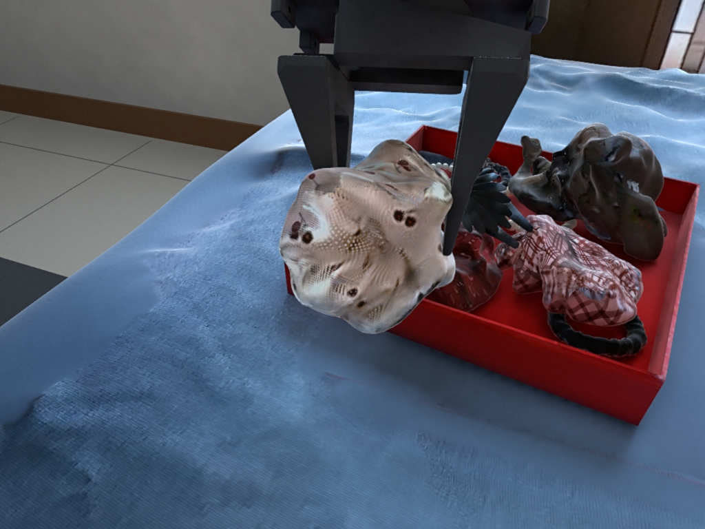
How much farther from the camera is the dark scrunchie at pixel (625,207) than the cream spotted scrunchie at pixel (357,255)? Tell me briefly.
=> Depth difference is 0.17 meters.
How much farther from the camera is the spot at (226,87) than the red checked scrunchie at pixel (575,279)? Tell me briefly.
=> Depth difference is 1.20 meters.
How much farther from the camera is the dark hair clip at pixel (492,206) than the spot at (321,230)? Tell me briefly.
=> Depth difference is 0.15 meters.
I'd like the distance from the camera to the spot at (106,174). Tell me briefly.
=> That's 1.50 meters.
